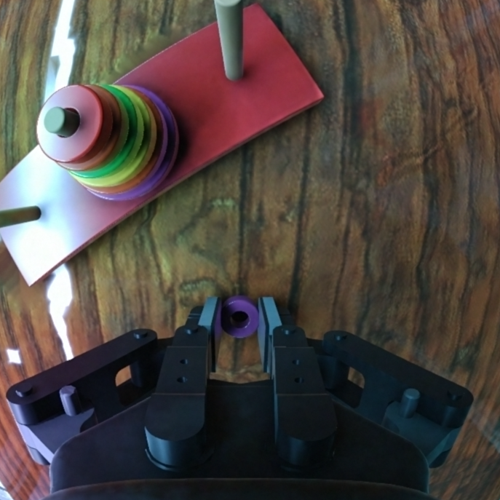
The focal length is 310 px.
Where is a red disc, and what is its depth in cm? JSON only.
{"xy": [82, 99], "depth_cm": 7.9}
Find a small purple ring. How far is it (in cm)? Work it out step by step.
Location: (225, 316)
Endpoints: (239, 295), (239, 337)
Size in the image = 337 - 295 = 42 px
Real size: about 2.1 cm
Depth = focal length * real size / size in the image = 310 * 2.1 / 42 = 15.5 cm
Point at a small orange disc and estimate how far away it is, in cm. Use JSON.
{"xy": [112, 153], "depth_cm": 9.2}
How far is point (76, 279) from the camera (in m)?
0.156
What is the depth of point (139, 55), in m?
0.133
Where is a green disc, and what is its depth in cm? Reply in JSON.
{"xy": [132, 141], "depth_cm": 9.8}
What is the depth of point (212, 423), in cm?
6.5
